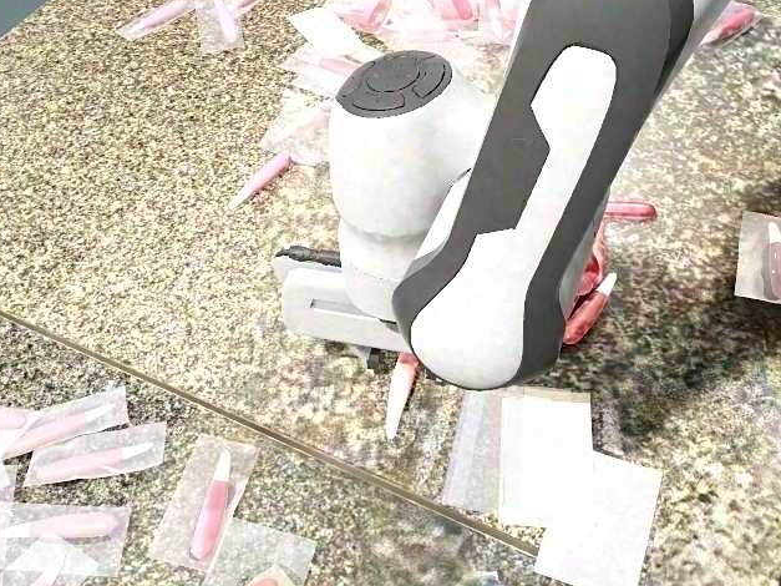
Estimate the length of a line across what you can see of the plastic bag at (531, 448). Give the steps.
Physical size ≈ 5.7 cm
Edges: (504, 448), (574, 449)
Apparent size = √((574 − 504)² + (449 − 448)²) = 70 px
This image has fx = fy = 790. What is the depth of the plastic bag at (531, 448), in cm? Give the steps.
Distance from the camera = focal length × physical size ÷ apparent size = 790 × 5.7 ÷ 70 = 64.3 cm
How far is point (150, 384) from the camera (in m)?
0.73
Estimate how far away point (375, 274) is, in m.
0.55
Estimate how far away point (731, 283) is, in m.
0.76
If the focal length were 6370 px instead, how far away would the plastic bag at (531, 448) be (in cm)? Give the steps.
Distance from the camera = focal length × physical size ÷ apparent size = 6370 × 5.7 ÷ 70 = 518.7 cm
